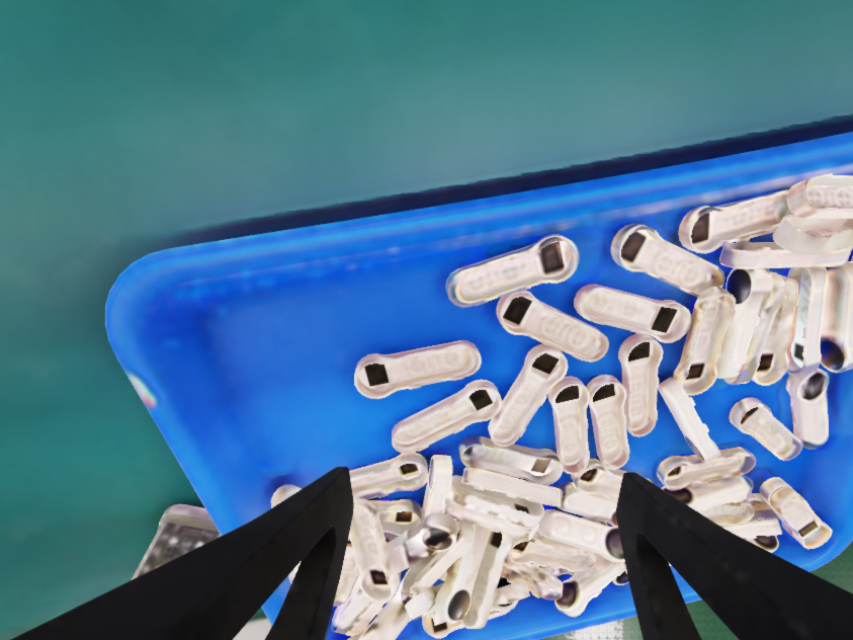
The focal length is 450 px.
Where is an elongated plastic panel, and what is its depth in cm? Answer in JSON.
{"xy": [449, 362], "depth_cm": 20.4}
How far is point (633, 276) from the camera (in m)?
0.201
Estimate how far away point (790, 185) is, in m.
0.188
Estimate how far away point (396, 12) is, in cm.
14.6
